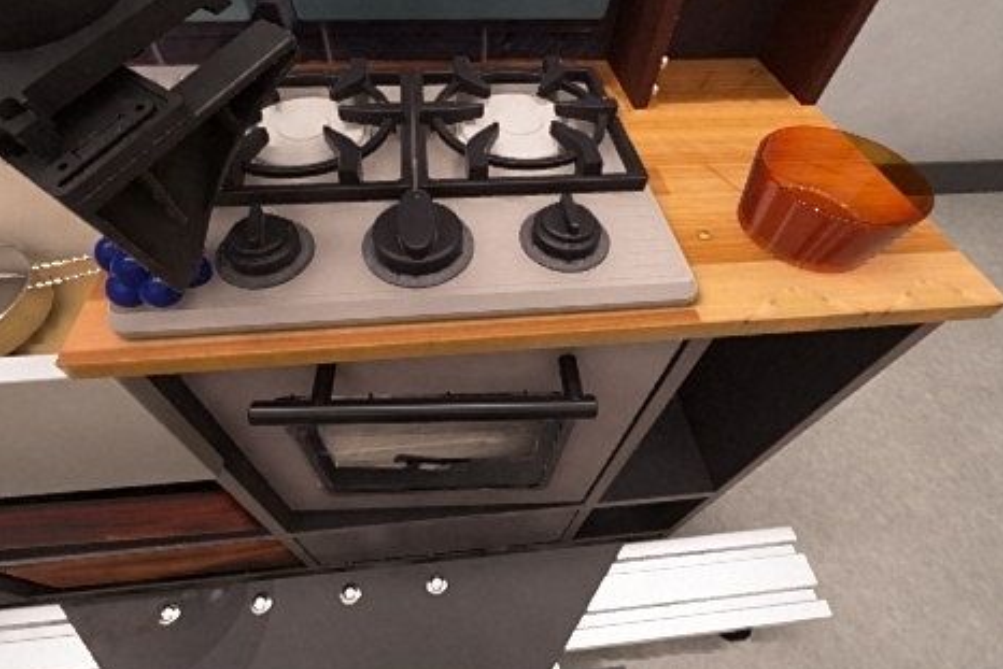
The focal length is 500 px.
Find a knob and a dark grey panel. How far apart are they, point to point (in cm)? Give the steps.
Knob: pixel (416, 237), depth ~ 25.3 cm
Dark grey panel: pixel (347, 551), depth ~ 61.4 cm
Gap across the image ~ 37.5 cm
Depth gap = 61.4 - 25.3 = 36.1 cm
Total distance = sqrt(gap across the image**2 + depth gap**2) = sqrt(37.5**2 + 36.1**2) = 52.1 cm
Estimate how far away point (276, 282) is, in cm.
25.7
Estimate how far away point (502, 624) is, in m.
0.53
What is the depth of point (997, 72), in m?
1.03
